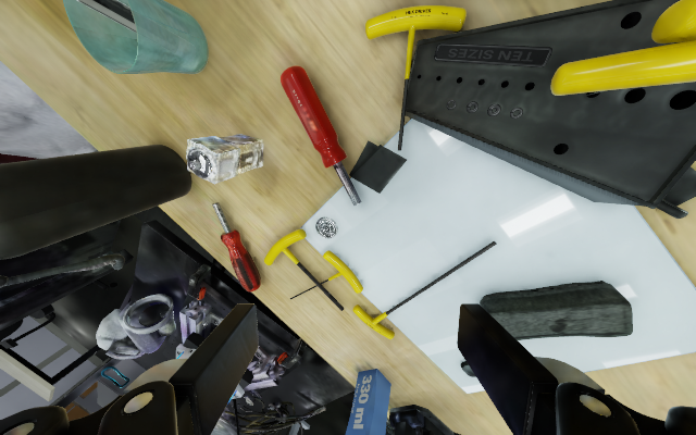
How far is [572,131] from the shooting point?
0.160 m

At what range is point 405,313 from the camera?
12.98 inches

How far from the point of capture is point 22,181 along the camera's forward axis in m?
0.193

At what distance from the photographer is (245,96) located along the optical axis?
0.258m

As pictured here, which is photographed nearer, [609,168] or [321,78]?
[609,168]

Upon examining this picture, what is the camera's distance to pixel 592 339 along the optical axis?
10.40 inches

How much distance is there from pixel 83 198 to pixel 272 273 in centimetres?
24.2

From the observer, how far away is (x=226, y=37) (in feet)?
0.773

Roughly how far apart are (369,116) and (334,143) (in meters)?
0.046

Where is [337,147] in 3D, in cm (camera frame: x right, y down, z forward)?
(-1.1, -7.6, 23.3)

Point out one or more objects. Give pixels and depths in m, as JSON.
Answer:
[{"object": "yellow wrench", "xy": [672, 57], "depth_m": 0.077}, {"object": "black bottle", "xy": [79, 184], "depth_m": 0.222}, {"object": "small rectangular block", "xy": [241, 148], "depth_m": 0.242}, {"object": "dark grey eraser", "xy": [544, 305], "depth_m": 0.239}, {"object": "red screwdriver", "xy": [308, 108], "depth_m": 0.216}]

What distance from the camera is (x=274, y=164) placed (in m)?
0.287

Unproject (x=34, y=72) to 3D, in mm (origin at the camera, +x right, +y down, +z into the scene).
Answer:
(-484, -224, 333)

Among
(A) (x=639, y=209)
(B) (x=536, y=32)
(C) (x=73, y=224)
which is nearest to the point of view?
(B) (x=536, y=32)

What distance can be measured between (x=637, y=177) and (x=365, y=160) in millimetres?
211

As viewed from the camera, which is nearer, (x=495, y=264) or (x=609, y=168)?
(x=609, y=168)

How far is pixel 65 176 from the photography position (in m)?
0.216

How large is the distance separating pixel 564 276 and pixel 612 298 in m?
0.037
